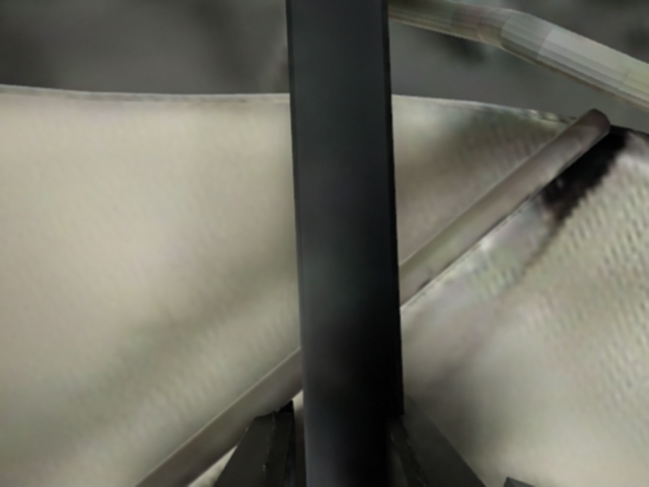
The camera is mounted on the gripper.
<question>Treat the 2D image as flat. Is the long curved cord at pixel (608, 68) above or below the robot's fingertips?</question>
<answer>Above</answer>
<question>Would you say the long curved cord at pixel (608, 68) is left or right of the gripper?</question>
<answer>Right</answer>
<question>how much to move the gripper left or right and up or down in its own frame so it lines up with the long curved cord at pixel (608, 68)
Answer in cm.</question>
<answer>4.3 cm right; 5.4 cm up</answer>
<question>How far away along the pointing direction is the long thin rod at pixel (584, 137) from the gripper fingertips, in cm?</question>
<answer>2.7 cm</answer>
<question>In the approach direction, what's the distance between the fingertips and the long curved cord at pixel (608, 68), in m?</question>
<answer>0.022 m</answer>
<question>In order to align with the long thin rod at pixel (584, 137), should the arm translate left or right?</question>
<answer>Right</answer>
